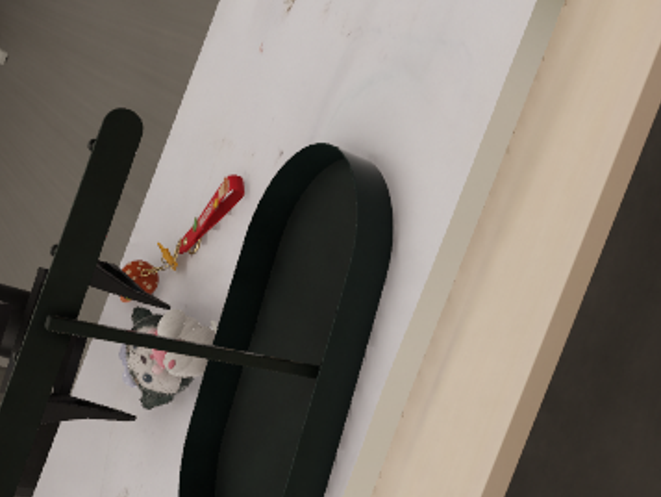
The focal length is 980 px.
The red strap keychain at pixel [215, 208] is at a depth of 851 mm.
The black hook stand at pixel [284, 351] is at a depth of 717 mm.
The surface at [367, 295] is at a depth of 629 mm.
The surface at [191, 325] is at a depth of 776 mm.
The surface at [356, 249] is at a depth of 621 mm.
The surface at [258, 240] is at a depth of 755 mm.
Of the surface at [78, 219] and the surface at [43, 449], the lower depth value goes to the surface at [78, 219].
Relative to the camera, the surface at [150, 405] sits at a depth of 852 mm.
